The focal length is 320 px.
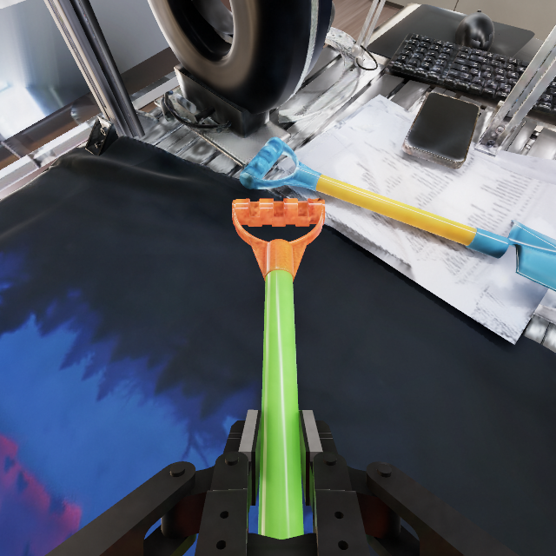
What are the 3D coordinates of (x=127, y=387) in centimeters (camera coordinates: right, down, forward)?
(-13.3, 9.7, 28.1)

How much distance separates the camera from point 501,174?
38.5 cm

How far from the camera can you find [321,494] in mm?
93

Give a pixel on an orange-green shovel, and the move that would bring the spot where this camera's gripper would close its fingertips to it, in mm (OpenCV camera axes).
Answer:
(283, 466), offset (1, 6, -14)

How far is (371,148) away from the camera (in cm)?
41.0

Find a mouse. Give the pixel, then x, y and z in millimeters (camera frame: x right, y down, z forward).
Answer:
(469, 31), at (325, -418, 538)

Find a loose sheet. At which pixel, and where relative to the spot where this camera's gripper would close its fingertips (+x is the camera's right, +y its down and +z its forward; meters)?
(307, 148), offset (0.039, -0.249, 0.268)

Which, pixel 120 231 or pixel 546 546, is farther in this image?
pixel 120 231

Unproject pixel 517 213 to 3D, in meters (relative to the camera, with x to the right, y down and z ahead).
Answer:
(0.266, -0.072, 0.352)

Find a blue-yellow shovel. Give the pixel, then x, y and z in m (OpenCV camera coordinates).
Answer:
(532, 267), at (0.229, -0.010, 0.286)

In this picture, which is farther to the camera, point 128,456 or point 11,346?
point 11,346

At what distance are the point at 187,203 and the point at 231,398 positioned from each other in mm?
230

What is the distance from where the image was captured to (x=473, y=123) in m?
0.424

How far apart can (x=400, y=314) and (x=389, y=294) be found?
0.074 ft

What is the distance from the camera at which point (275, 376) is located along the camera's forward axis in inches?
6.53

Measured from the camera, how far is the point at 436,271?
323 mm

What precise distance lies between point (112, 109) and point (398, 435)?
1.527 feet

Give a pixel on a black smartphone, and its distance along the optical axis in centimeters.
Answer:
(448,138), 40.3 centimeters

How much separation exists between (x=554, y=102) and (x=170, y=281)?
1.933 feet

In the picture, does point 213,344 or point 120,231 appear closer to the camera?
point 213,344

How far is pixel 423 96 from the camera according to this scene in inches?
19.55

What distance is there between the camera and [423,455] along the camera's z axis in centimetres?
25.5
